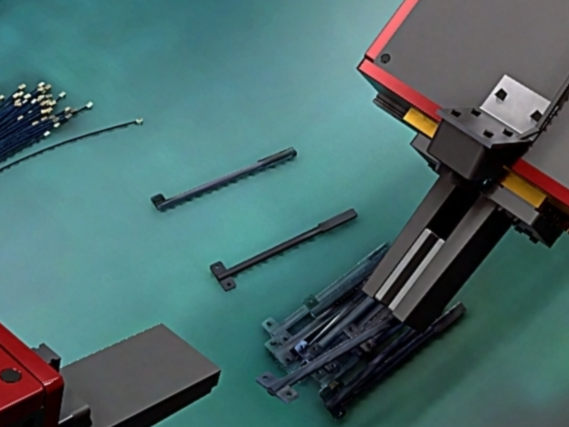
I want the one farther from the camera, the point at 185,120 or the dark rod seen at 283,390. the point at 185,120
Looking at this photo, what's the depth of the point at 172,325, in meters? 0.578 m
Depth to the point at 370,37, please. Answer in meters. 0.727 m
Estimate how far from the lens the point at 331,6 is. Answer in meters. 0.742 m
